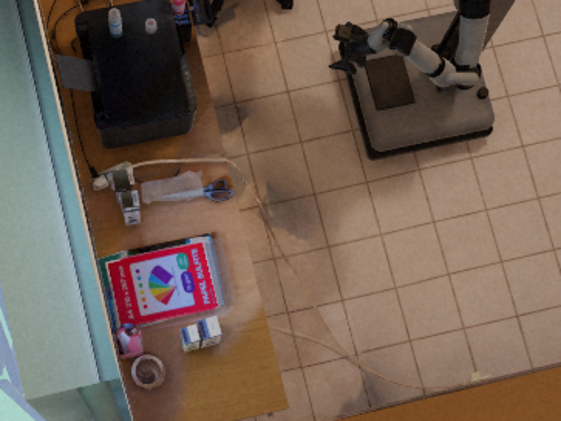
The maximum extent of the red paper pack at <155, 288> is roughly 0.35 metres.
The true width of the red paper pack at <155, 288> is 0.21 metres.
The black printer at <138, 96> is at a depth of 3.46 metres.
